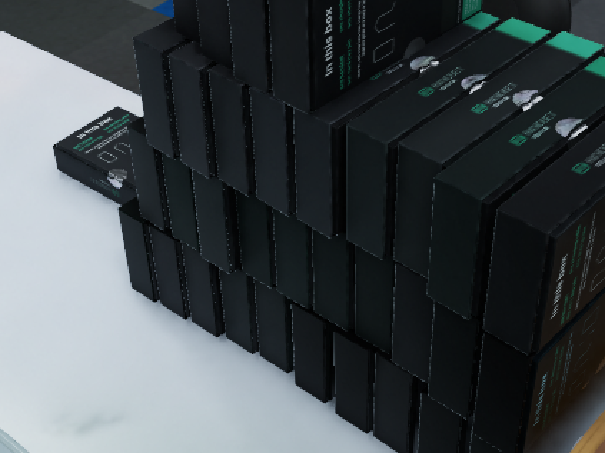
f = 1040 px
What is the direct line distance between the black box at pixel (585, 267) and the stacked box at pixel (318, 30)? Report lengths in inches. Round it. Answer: 9
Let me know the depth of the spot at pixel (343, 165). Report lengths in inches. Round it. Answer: 30
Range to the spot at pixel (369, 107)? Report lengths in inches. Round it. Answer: 30
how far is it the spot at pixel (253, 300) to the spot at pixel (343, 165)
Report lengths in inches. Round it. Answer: 9
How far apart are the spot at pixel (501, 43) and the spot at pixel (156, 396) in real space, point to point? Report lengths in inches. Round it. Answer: 17
